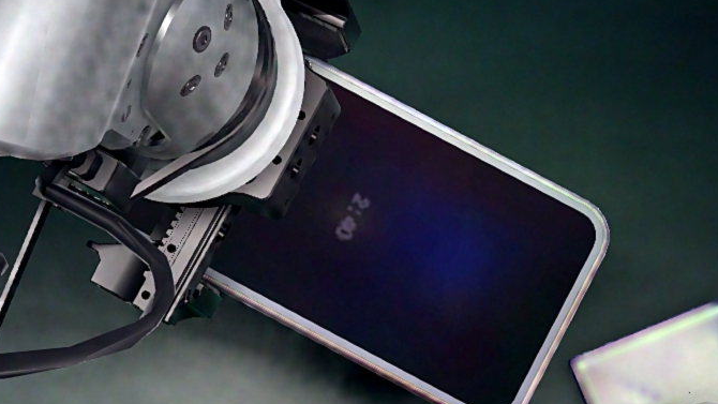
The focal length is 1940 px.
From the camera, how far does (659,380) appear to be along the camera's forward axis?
649 millimetres

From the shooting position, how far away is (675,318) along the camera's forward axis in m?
0.653

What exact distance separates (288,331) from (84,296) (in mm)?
70

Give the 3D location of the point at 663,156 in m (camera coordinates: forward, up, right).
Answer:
(0.669, 0.015, 0.105)

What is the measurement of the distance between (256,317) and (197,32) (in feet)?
0.841

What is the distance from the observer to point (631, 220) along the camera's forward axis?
0.663 m

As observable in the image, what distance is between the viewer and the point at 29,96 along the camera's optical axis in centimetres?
35.6

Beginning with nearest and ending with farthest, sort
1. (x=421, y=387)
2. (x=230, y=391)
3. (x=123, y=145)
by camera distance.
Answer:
(x=123, y=145) → (x=421, y=387) → (x=230, y=391)

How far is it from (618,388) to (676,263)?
49mm

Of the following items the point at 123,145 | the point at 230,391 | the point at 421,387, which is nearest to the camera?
the point at 123,145

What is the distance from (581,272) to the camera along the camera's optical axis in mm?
589

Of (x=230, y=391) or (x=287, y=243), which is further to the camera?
(x=230, y=391)

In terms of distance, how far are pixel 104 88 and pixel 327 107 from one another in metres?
0.140

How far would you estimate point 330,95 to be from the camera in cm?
50.0

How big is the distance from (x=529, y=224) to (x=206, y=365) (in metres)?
0.126

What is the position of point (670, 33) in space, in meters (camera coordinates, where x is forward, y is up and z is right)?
(0.678, 0.059, 0.108)

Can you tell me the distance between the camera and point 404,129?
1.939ft

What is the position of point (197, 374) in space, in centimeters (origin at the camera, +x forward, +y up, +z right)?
(64.4, -5.8, -5.4)

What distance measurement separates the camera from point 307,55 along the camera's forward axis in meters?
0.592

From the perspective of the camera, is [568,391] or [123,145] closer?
[123,145]

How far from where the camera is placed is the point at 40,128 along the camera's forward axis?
1.181ft

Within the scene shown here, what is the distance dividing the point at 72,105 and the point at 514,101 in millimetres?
326
